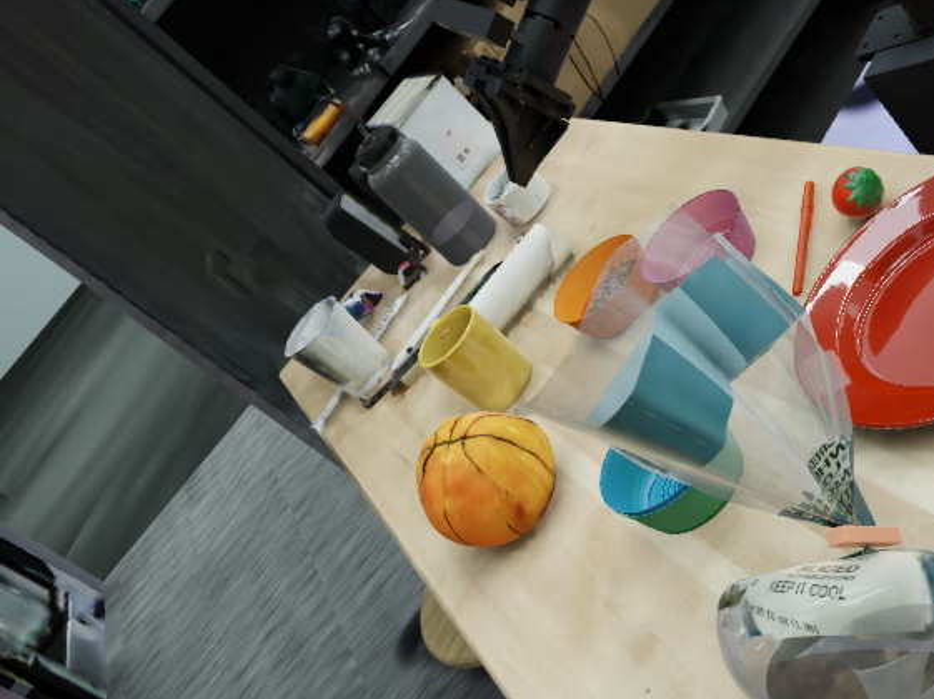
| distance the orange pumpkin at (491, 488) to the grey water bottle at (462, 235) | 0.63 meters. |
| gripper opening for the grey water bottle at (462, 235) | 0.09 meters. |
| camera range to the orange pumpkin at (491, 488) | 1.00 meters. |
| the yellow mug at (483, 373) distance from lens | 1.19 meters. |
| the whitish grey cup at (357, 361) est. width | 0.09 meters. |
